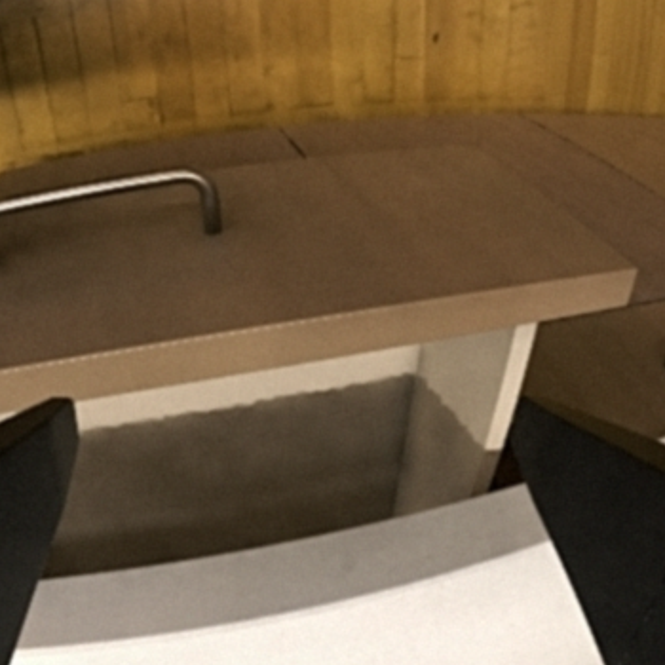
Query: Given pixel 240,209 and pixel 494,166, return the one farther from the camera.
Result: pixel 494,166
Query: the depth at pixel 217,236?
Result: about 247 mm
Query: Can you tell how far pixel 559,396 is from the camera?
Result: about 392 mm
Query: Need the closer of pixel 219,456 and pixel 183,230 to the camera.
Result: pixel 183,230
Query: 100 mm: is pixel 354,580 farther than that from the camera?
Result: yes
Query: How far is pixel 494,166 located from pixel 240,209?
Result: about 151 mm
